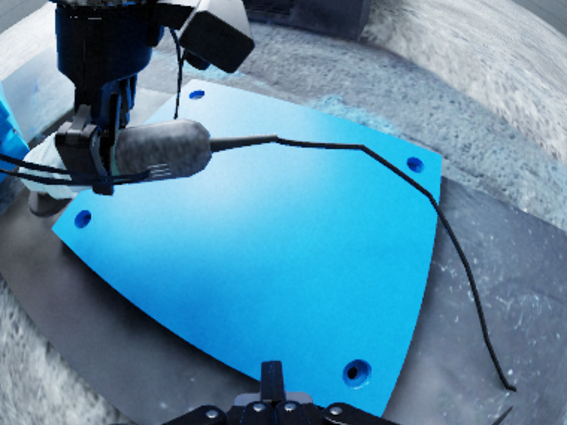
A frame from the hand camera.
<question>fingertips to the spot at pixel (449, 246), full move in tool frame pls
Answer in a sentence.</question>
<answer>In the end effector's own frame, reaching the spot at pixel (449, 246) takes a move of 9.5 inches right, 1.3 inches up and 6.5 inches forward.</answer>
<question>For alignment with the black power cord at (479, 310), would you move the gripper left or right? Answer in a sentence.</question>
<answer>The answer is right.</answer>
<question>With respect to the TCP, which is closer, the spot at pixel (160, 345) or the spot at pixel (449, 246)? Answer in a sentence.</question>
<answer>The spot at pixel (160, 345) sits closer.</answer>
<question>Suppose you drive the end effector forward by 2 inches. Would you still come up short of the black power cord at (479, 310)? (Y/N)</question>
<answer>Y.</answer>
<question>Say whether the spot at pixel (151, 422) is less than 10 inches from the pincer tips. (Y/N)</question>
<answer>Y.</answer>
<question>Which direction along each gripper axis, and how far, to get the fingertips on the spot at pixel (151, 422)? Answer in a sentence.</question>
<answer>You'd move 4.8 inches left, 5.5 inches down and 2.8 inches forward.</answer>
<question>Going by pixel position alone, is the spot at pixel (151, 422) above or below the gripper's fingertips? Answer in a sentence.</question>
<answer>In the 2D image, the spot at pixel (151, 422) is below the gripper's fingertips.</answer>
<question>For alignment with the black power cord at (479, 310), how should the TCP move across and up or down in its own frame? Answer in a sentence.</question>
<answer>Shift 9.0 inches right and 1.1 inches down.</answer>
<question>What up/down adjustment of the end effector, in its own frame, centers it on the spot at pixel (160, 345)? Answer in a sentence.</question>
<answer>Shift 2.4 inches down.</answer>
